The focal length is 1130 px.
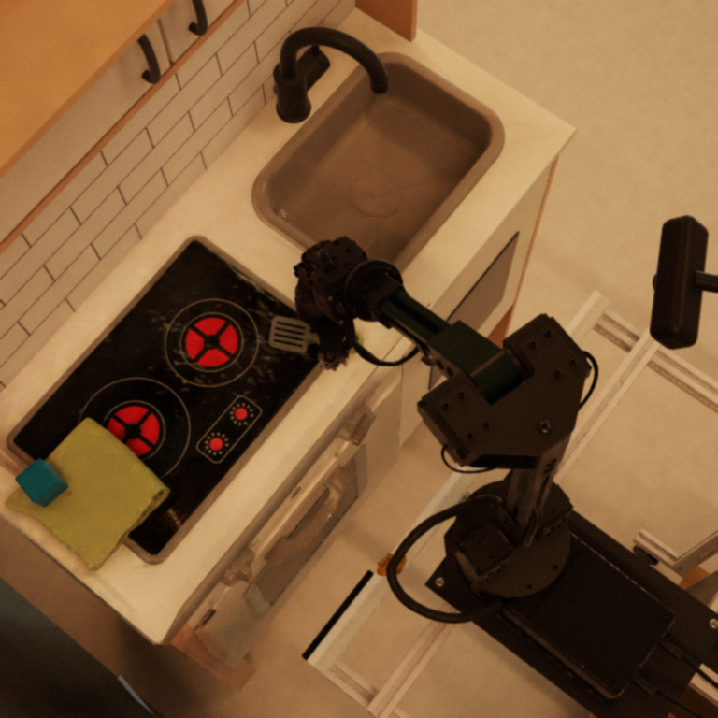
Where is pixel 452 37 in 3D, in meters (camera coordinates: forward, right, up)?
(2.022, 0.168, 0.573)

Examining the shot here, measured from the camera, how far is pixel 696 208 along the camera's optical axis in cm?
189.8

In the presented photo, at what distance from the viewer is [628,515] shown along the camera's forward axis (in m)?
1.724

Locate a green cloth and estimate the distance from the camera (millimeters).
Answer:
(120, 493), 1043 millimeters

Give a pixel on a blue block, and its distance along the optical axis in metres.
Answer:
[37, 476], 1.020 metres

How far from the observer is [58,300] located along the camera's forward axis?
3.530ft

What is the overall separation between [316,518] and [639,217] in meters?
0.959

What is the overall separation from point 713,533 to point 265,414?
680mm

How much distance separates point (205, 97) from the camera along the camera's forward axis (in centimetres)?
107.6

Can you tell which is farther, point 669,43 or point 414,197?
point 669,43

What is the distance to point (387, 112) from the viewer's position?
1264 millimetres

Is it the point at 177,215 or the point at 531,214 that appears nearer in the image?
the point at 177,215

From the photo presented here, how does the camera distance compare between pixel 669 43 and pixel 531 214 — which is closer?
pixel 531 214

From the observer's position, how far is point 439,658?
5.438 feet

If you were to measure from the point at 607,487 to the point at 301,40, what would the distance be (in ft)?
3.108

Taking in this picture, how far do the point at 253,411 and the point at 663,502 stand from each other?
88.1 cm

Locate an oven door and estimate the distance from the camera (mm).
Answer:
(297,560), 1364 mm

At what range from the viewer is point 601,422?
109.3 cm

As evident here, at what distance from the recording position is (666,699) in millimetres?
1002

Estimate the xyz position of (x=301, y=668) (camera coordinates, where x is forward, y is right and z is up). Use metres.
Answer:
(1.656, -0.084, -0.453)
